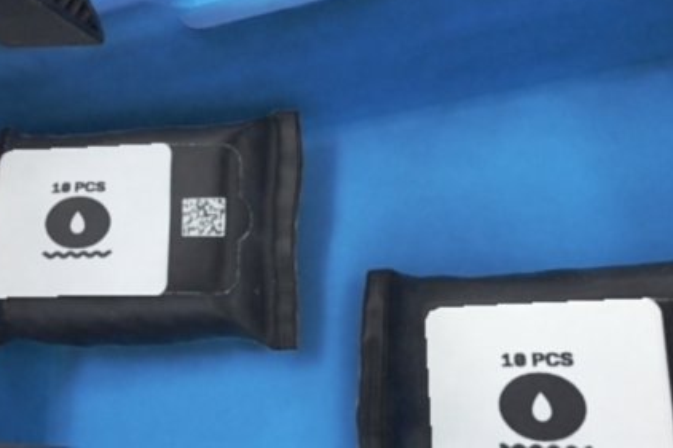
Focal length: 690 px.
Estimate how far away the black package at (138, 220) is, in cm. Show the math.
Physical span: about 7.8 cm
Edge pixels: (138, 347), (139, 127)
Apparent span = sqrt((139 - 138)^2 + (347 - 127)^2) = 220 px
Distance = focal length * physical span / apparent span = 690 * 7.8 / 220 = 24.5 cm
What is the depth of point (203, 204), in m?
0.24
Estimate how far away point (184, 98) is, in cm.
25.4
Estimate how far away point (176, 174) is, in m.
0.24
